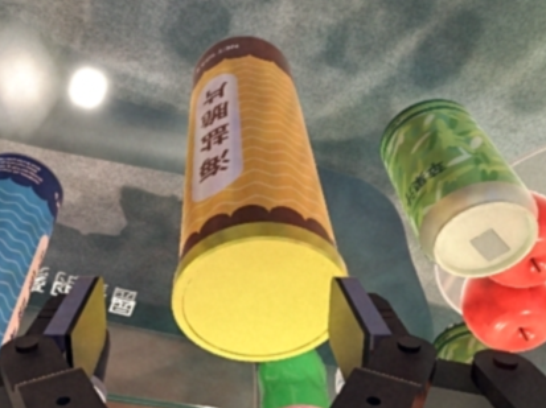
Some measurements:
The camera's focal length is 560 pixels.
axial distance tip to the green can @ <463, 181> - 145 mm
gripper proximity winner the spot at <0, 218> vs the yellow chips can @ <230, 272> - the yellow chips can @ <230, 272>
the green can @ <463, 181> side relative to gripper (left/right) - right
